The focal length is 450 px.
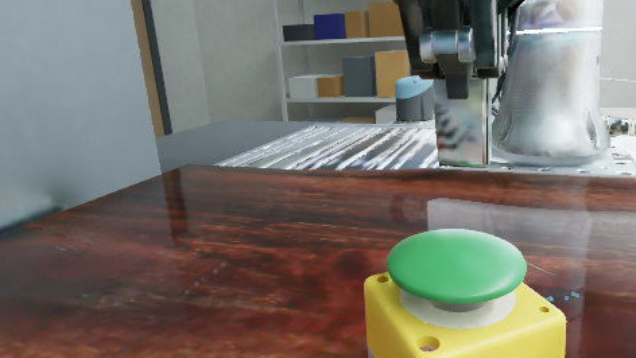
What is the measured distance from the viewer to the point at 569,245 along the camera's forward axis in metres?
0.366

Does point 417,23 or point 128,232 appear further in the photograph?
point 128,232

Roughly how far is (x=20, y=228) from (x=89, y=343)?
29.4cm

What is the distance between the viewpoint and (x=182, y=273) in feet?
1.329

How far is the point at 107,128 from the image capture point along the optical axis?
0.647m

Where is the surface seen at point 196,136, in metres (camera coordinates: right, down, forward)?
(-0.330, -0.124, 1.348)

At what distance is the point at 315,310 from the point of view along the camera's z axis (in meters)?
0.326

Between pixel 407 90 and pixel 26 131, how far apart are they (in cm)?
97.8

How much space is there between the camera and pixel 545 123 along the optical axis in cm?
52.5

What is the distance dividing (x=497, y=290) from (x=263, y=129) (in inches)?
48.82

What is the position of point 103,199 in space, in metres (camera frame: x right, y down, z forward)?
(-0.264, 0.024, 0.631)

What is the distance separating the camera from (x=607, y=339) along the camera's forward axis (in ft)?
0.827

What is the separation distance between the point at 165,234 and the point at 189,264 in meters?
0.086

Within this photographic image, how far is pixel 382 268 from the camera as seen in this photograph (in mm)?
370

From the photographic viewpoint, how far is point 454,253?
182 millimetres

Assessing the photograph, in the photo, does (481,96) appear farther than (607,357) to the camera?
No

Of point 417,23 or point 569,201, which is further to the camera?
point 569,201
